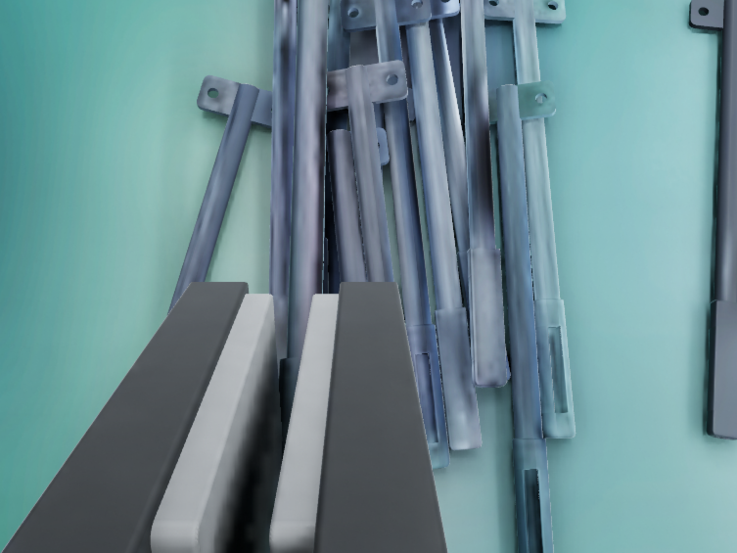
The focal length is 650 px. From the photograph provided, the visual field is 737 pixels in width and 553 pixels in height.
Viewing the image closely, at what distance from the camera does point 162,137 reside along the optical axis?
131 mm

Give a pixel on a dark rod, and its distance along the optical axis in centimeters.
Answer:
(721, 345), 11.8 centimeters

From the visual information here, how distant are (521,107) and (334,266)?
0.161ft

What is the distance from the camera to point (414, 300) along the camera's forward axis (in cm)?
11.7

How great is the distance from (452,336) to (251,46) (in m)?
0.07

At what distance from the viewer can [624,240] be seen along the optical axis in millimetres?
128

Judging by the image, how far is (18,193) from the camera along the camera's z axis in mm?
127

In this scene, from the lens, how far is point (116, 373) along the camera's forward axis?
0.12 m

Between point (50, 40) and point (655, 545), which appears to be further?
point (50, 40)

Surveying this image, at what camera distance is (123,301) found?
12.2cm

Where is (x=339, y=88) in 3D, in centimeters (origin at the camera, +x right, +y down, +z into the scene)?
(-0.5, -3.5, 12.2)

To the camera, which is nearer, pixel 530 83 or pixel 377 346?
pixel 377 346

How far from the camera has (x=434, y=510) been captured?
4.2 centimetres

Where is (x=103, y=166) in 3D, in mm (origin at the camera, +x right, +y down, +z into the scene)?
(-52, -22, 129)

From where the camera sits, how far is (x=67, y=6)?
139 millimetres

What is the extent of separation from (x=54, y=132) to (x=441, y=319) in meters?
0.09

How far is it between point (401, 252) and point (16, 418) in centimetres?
7.4

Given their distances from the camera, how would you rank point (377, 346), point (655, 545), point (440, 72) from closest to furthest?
point (377, 346) → point (655, 545) → point (440, 72)
